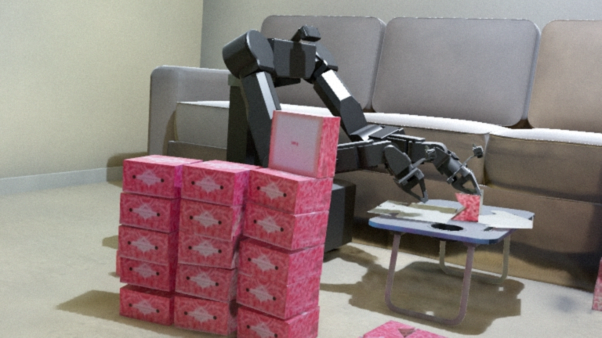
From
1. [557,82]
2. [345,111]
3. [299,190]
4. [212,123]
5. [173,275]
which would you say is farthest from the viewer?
[212,123]

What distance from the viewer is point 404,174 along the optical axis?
181.4cm

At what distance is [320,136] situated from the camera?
147.2 cm

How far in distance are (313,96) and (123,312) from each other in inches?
68.71

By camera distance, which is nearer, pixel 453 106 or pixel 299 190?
pixel 299 190

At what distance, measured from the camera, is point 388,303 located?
5.859 feet

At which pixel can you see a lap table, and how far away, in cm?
(493, 236), 164.8 cm

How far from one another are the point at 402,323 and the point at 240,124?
886 mm

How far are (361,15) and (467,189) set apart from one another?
1681mm

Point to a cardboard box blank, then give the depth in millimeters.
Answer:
(472,203), 1807 millimeters

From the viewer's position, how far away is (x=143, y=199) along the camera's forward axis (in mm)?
1559

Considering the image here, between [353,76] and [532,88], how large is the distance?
0.799m

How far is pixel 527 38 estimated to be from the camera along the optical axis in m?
2.682

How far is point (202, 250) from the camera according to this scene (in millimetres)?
1514

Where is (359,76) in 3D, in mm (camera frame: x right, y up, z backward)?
(270, 430, -3028)

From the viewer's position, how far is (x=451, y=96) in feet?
9.117

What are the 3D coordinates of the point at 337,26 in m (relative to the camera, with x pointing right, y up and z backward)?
(0.173, 0.681, -3.113)

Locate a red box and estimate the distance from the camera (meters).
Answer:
(165, 242), 1.548 meters

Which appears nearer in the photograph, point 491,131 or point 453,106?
point 491,131

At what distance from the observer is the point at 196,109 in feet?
9.231
